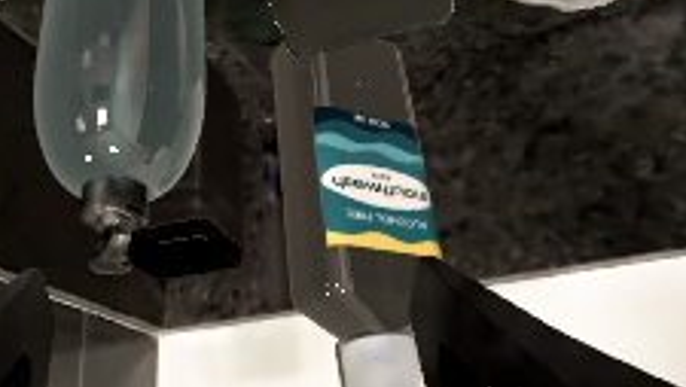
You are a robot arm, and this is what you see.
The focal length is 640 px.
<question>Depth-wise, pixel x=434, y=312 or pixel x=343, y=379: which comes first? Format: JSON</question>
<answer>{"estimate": "pixel x=434, y=312"}</answer>
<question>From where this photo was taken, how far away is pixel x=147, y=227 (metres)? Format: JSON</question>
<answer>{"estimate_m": 0.352}</answer>
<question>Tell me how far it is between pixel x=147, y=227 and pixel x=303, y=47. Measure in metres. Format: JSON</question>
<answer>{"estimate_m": 0.148}</answer>
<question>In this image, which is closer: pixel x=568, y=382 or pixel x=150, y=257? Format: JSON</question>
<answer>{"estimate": "pixel x=568, y=382"}</answer>
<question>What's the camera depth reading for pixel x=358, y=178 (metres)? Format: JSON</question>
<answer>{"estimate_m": 0.348}</answer>
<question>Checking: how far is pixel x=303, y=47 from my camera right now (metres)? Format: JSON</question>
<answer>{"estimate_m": 0.273}</answer>
